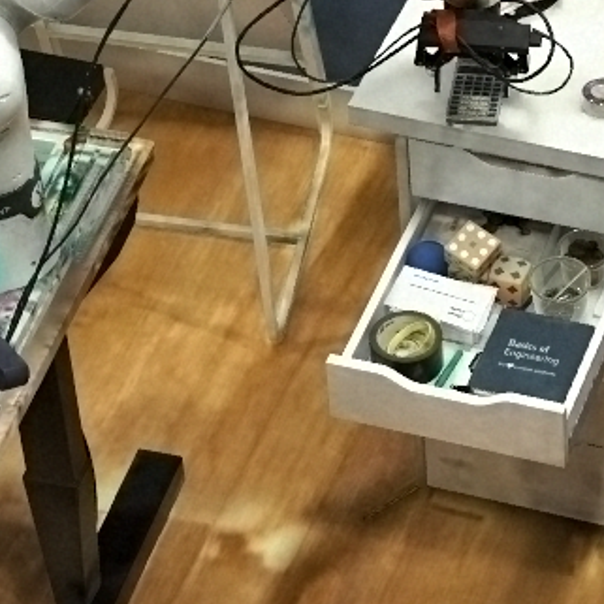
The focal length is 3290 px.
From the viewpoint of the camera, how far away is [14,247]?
408.1cm

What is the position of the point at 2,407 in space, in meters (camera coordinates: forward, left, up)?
(4.037, 0.366, -0.129)

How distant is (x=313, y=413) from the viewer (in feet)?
16.545

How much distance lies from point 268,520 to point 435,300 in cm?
61.5

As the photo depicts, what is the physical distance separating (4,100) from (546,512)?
135.5cm

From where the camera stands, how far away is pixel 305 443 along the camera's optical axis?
16.395ft

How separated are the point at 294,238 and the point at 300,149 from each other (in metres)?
0.240

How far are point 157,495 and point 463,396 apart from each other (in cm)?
66.6

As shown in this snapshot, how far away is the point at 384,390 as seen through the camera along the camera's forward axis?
427.5cm

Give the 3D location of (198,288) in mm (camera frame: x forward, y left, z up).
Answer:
(5262, 165, 21)

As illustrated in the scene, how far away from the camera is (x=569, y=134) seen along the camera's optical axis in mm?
4332

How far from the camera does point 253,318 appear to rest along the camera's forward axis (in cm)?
520.3

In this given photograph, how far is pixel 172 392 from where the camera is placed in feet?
16.715

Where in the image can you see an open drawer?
(365, 403)

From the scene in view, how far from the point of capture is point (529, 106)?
437.8cm

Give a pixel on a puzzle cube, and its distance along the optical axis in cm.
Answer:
(471,239), 443.2 cm
